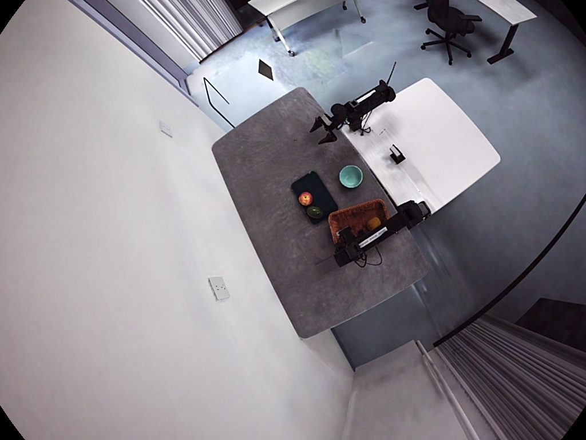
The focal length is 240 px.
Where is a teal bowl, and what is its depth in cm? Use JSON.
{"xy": [353, 177], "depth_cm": 123.6}
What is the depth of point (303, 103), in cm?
141.6
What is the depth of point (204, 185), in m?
1.179
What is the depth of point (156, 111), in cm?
105.4
